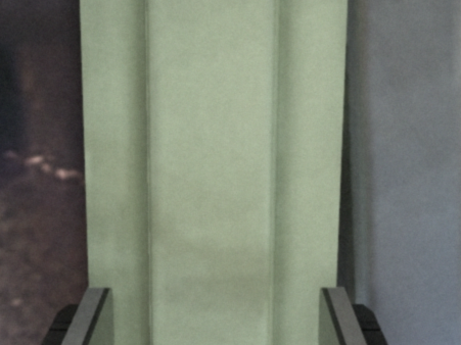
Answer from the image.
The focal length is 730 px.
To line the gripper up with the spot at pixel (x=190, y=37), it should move 8mm to the left and 81mm up.
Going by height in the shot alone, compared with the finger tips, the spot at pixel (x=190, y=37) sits higher.
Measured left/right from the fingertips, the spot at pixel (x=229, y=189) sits 4mm to the right.
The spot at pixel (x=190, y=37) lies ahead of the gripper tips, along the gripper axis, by 17mm.
